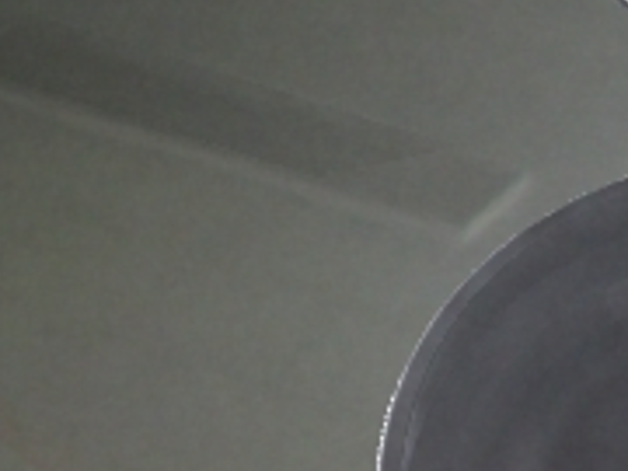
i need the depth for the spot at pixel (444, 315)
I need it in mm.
178 millimeters.
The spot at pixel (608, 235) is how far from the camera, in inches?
7.6 inches.
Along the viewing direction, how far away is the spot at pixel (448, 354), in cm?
17.9 centimeters.
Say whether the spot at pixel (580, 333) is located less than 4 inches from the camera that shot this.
No.
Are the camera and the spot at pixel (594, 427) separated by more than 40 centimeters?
No.
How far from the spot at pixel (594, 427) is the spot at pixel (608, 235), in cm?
2.2 centimeters.
